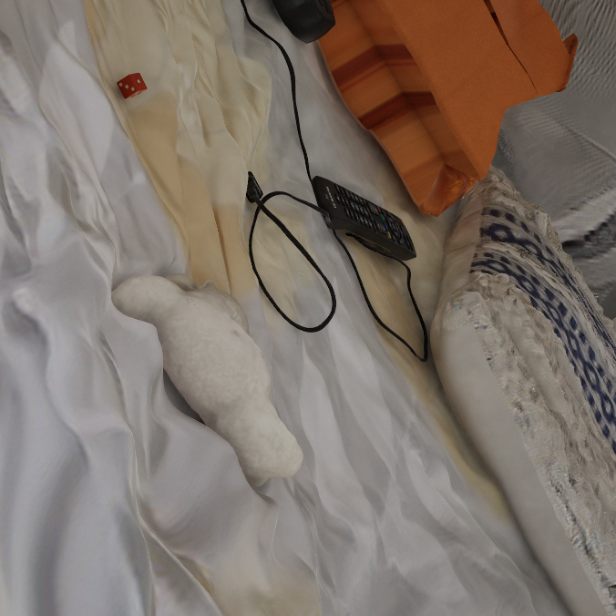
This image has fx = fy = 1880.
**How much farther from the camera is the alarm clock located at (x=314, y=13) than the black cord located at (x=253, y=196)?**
about 27 centimeters

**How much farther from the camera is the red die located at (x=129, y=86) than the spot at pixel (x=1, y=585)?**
about 45 centimeters

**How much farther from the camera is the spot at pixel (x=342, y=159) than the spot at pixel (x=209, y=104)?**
about 30 centimeters

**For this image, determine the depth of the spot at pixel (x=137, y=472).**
about 123 centimeters

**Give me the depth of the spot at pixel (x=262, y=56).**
about 180 centimeters

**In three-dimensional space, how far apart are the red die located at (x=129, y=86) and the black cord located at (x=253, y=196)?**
about 19 centimeters

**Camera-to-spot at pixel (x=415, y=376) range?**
about 191 centimeters

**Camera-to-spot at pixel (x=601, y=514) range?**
about 196 centimeters

